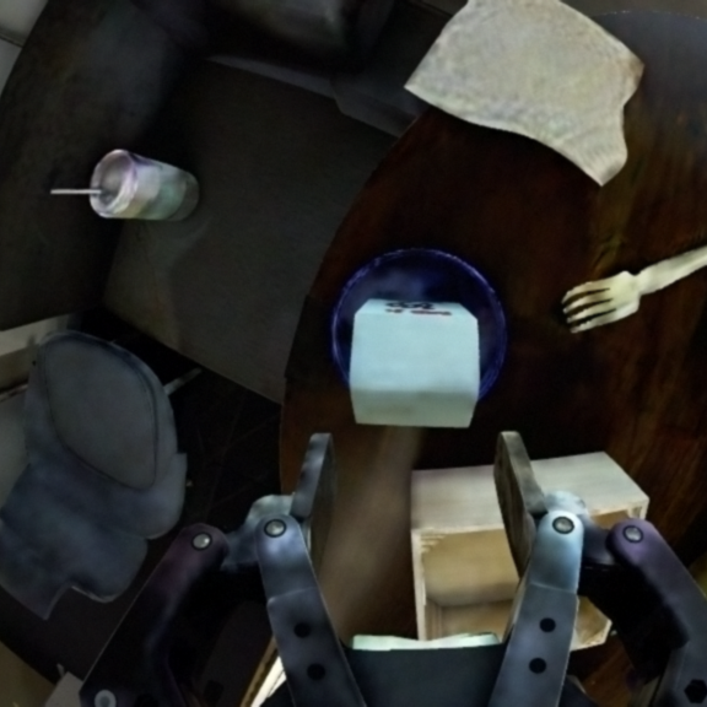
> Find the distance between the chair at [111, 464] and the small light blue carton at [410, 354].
About 48.6 in.
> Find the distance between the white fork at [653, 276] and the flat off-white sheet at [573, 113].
About 4.3 in.
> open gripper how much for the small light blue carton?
About 2.0 in.
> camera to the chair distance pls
About 37.7 in.
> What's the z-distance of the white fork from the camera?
About 8.5 in.
